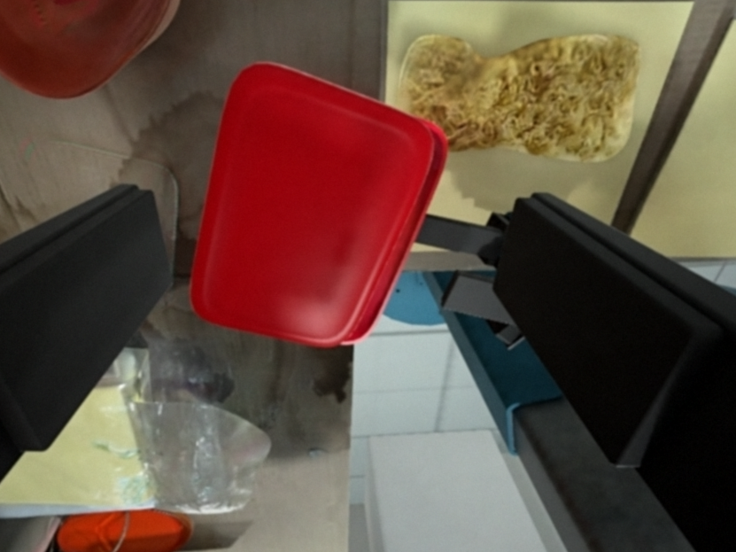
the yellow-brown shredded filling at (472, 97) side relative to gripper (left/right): right
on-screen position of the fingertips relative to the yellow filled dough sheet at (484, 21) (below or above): below
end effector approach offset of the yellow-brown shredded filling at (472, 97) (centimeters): 24.2
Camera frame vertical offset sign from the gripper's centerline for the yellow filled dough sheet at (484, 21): up
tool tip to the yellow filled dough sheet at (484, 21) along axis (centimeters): 25.0
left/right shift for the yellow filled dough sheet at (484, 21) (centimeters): 11.1 right
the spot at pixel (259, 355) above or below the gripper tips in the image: below
